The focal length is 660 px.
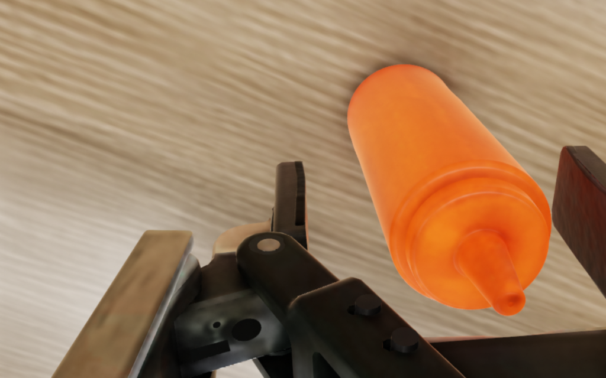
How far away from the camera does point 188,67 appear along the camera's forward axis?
0.692ft

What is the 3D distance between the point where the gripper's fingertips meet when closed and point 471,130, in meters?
0.024

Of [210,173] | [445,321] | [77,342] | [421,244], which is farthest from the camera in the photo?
[445,321]

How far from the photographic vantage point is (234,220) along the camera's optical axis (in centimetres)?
23.7

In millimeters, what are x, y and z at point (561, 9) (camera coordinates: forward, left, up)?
(204, -80, 56)

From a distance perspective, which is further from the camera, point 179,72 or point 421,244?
point 179,72

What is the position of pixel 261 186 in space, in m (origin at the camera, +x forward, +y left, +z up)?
(0.231, 0.014, 0.001)

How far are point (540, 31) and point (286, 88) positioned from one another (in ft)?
0.269

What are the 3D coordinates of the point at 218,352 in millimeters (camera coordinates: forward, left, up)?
(105, 13, -26)

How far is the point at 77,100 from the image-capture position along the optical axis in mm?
216

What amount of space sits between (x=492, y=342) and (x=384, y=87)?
10.8 centimetres

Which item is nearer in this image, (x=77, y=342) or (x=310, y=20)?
(x=77, y=342)

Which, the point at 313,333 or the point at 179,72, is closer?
the point at 313,333

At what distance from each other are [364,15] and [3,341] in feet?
0.614

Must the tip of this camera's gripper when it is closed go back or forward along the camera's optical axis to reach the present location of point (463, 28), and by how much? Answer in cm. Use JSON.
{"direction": "forward", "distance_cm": 3.3}

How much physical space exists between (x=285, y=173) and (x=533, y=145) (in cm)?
10.8

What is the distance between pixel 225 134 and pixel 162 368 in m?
0.122

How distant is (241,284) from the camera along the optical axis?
12.0 cm

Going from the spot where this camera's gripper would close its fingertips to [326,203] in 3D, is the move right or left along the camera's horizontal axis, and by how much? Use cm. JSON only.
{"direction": "left", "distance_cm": 2.4}

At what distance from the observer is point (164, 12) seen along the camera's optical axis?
0.203 metres

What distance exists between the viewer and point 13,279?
0.247 meters

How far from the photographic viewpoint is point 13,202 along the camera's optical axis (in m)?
0.233

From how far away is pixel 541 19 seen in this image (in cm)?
20.5

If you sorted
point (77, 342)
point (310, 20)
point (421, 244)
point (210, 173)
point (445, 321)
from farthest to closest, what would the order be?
1. point (445, 321)
2. point (210, 173)
3. point (310, 20)
4. point (421, 244)
5. point (77, 342)

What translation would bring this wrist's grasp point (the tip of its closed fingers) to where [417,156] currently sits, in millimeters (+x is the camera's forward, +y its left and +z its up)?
(-28, 7, 4)

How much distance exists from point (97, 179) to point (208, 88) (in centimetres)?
5.2

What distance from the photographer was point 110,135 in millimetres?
221
